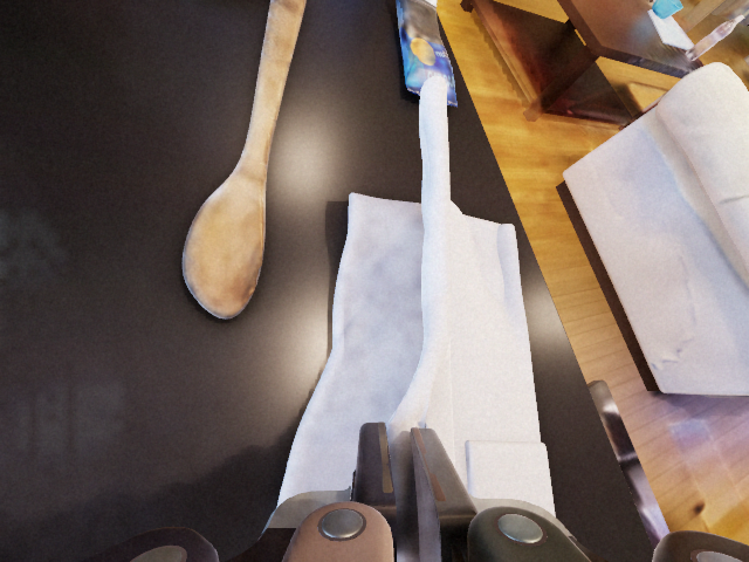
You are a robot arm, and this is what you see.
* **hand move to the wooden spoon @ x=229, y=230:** left: 0.09 meters / up: 0.09 meters / forward: 0.09 meters
